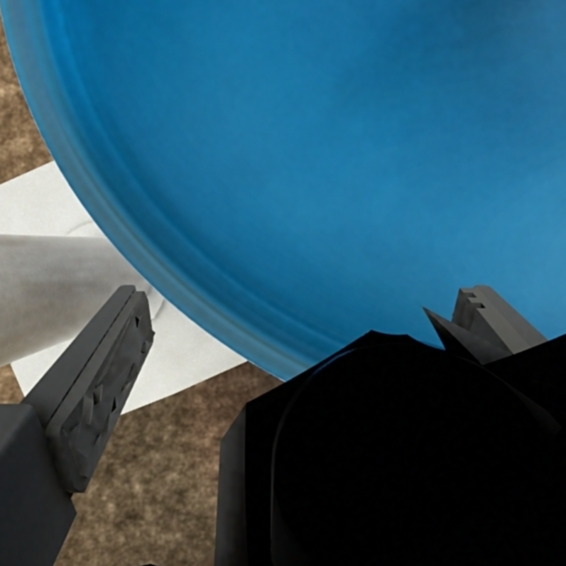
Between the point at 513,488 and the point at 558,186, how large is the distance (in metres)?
0.242

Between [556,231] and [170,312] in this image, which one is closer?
[556,231]

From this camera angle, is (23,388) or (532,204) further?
(23,388)

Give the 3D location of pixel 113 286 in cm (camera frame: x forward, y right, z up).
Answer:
(62.9, -28.0, -0.4)

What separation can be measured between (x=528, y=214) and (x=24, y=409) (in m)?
0.235

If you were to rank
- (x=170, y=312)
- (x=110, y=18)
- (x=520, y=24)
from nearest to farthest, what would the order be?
1. (x=520, y=24)
2. (x=110, y=18)
3. (x=170, y=312)

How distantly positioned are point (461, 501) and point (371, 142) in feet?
0.709

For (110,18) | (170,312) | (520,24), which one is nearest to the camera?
(520,24)

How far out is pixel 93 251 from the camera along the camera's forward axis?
0.606 m

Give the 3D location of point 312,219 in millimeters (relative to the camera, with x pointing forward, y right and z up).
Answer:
(220, 17, 38)

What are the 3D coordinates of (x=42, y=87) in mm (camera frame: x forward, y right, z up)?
(227, -149, 122)

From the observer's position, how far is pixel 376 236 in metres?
0.216

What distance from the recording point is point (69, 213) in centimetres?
78.7

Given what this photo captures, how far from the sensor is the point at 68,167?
0.224 meters

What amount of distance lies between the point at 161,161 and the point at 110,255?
47.5 centimetres

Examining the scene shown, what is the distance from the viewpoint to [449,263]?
21.4 centimetres

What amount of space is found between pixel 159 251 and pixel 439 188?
16.6cm

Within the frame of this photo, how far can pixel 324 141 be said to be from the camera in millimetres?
212

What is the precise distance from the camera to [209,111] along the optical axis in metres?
0.221

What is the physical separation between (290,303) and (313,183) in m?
0.073

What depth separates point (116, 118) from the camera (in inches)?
9.30

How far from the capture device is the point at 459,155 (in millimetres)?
205

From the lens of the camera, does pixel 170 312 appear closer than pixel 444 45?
No
